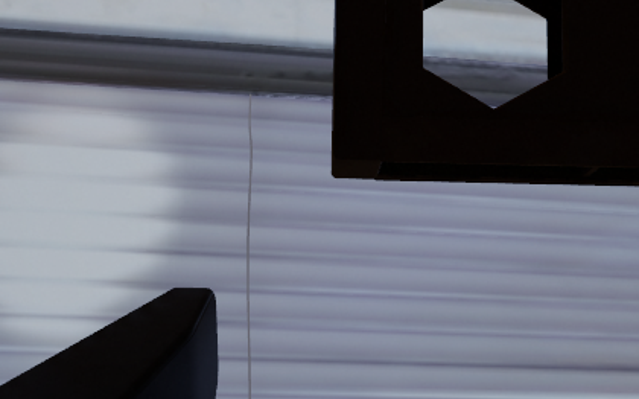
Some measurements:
[request] In three-dimensional space, how far apart are the surface at (353,124) and the surface at (57,386)?
a. 65 mm b. 94 mm c. 31 mm d. 45 mm
[reply] b.
[request] Distance from the surface at (559,81) to the surface at (165,322)?
a. 95 mm b. 53 mm
[reply] a.
[request] Where along the depth axis is the surface at (57,386), counting from the camera?
a. 79 mm b. 36 mm c. 170 mm d. 17 mm
[reply] a.
[request] What's the distance to the surface at (540,89) from the camera position?
a. 286 mm b. 169 mm
[reply] b.
